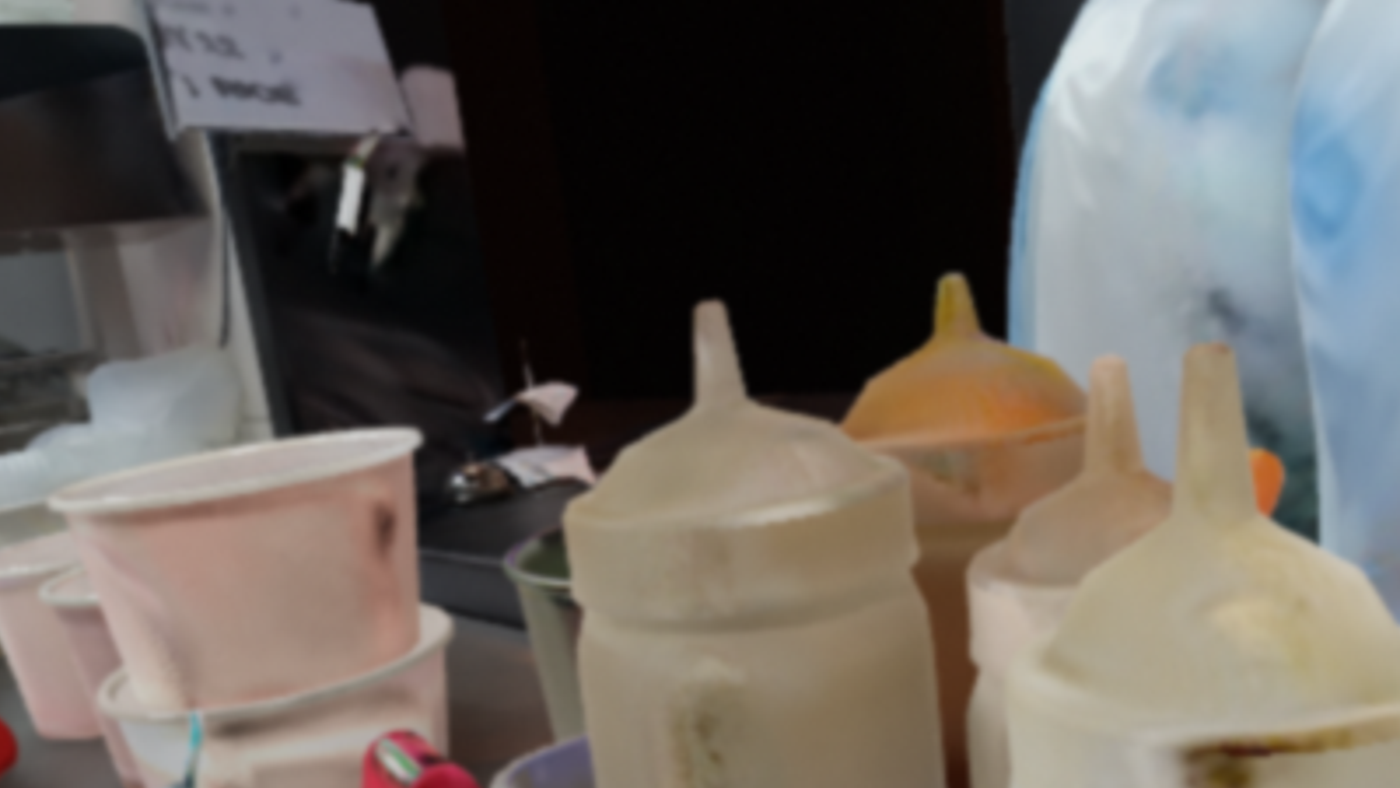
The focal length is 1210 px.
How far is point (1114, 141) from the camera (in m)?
0.299
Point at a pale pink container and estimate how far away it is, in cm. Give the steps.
Pixel: (316, 555)
Opposite edges: (105, 617), (416, 562)
Apparent span = sqrt((416 - 105)^2 + (617 - 562)^2) = 316 px
Physical span ≈ 11.4 cm
Depth = focal length * physical span / apparent span = 1210 * 11.4 / 316 = 43.7 cm
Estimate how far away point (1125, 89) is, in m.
0.295
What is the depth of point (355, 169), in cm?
98.5
